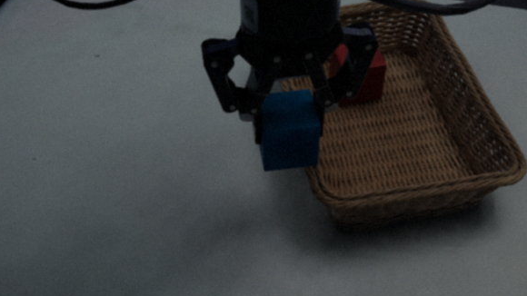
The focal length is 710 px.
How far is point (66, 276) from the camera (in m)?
0.676
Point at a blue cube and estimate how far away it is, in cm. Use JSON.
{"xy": [301, 135], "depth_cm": 61.2}
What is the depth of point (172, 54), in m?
0.888
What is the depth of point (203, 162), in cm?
76.6
